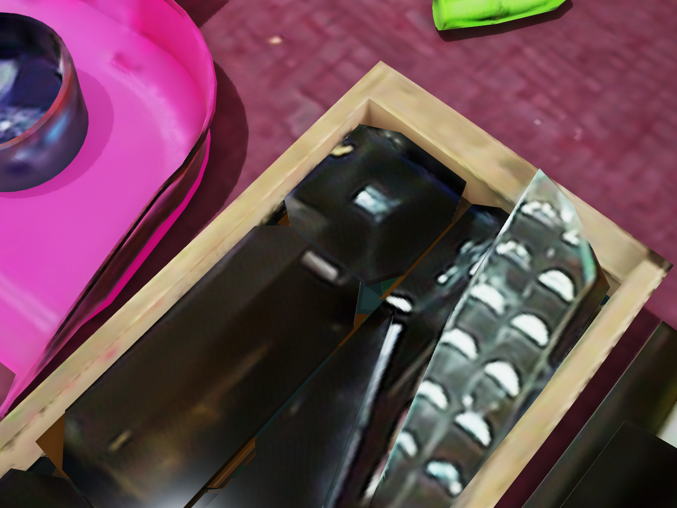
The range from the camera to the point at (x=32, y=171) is 8.7 in.
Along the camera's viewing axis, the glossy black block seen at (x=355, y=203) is 7.6 in out.
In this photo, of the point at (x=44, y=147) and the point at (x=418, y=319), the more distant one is the point at (x=44, y=147).
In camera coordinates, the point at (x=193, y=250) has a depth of 7.2 in.
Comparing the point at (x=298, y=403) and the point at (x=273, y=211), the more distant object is the point at (x=273, y=211).
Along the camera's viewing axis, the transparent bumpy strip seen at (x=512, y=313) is 6.7 in out.
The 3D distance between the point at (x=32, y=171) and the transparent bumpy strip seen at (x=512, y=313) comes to 5.9 in.
